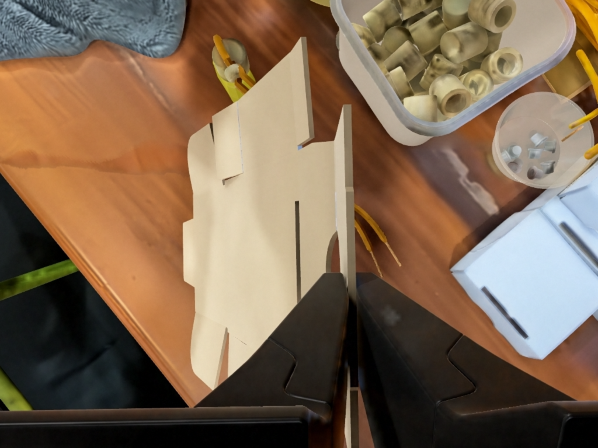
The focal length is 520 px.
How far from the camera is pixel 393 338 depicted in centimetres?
7.4

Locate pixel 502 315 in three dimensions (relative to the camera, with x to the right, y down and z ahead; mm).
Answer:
(129, 58, 333)

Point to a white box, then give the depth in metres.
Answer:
[527,311], 0.333 metres

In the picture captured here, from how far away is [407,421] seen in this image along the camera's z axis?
0.07 metres

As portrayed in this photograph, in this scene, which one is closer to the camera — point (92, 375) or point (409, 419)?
point (409, 419)

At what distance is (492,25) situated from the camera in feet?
1.05

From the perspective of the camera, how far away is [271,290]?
0.617 ft

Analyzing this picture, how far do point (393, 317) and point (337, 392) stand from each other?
0.063 feet

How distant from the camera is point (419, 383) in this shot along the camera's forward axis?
0.207 feet

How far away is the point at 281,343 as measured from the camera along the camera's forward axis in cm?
7.3

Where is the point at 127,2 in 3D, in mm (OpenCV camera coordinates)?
(-120, -155, 367)

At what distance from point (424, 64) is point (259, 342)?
0.742 ft

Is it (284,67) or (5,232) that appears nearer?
(284,67)

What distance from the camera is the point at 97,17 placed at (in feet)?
1.20

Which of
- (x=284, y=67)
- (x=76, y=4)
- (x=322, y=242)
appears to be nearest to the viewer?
(x=322, y=242)

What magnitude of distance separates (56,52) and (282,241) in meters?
0.29

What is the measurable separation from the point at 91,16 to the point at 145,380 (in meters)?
0.65

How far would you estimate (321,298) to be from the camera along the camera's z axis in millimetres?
91
